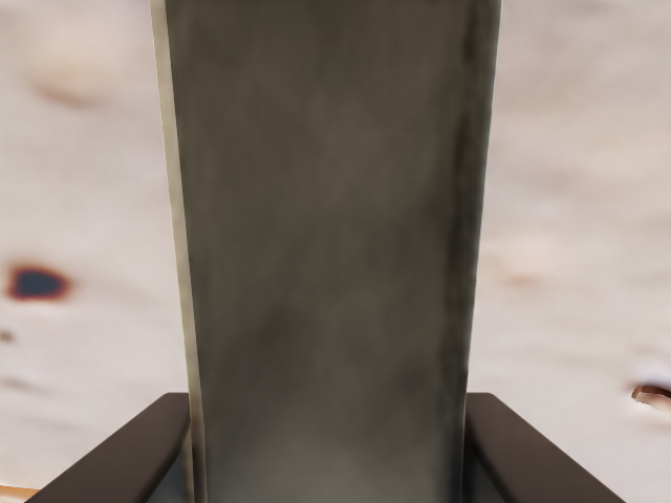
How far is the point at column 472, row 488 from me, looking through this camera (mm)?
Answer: Around 88 millimeters.
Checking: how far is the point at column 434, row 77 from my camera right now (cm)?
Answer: Around 6.7 centimeters.
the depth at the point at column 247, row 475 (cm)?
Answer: Around 8.6 centimeters.
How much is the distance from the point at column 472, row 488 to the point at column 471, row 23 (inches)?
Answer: Around 1.7 inches.
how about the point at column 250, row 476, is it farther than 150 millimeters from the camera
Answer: No.
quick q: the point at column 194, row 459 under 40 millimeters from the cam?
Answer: No.
